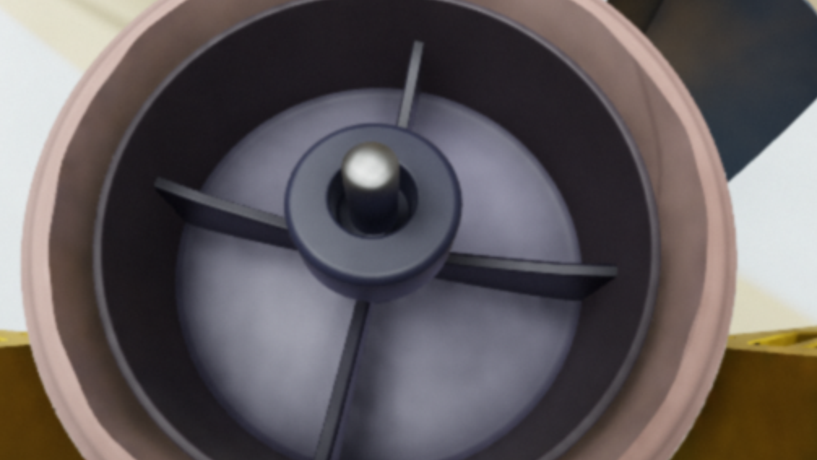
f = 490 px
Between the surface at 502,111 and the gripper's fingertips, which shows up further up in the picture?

The surface at 502,111 is further up in the picture.

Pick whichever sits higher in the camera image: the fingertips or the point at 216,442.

In the camera image, the fingertips appear higher than the point at 216,442.

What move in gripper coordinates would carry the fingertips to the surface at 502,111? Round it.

It's 2 centimetres to the right, 4 centimetres up and 2 centimetres forward in the gripper's frame.

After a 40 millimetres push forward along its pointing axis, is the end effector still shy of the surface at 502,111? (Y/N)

N.

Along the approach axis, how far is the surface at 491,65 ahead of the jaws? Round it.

Approx. 1 centimetre.

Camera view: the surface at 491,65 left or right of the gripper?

Right.

